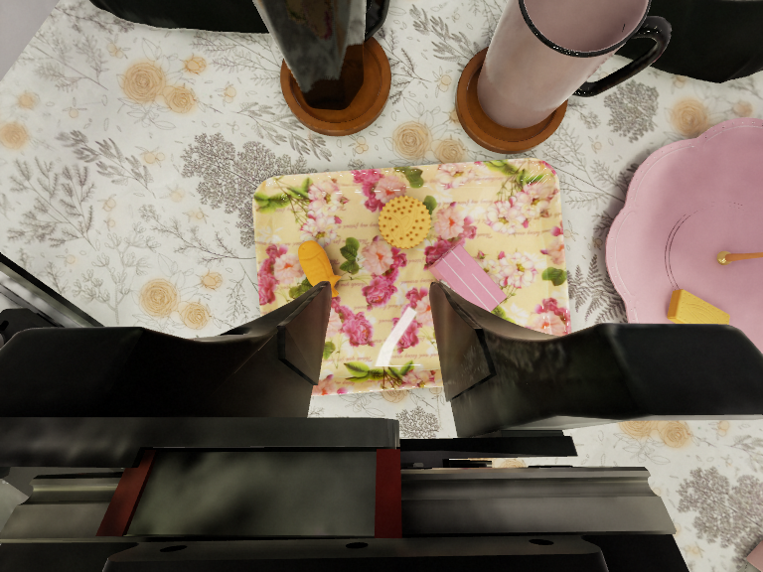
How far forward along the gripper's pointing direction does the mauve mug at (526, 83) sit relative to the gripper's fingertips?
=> 160 millimetres
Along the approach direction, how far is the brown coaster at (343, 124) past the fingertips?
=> 188 millimetres
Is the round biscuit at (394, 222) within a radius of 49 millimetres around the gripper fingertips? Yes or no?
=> no
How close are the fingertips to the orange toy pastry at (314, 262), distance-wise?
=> 116 millimetres
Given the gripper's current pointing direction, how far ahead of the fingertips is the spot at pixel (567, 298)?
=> 40 millimetres
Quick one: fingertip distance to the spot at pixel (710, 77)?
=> 414 millimetres
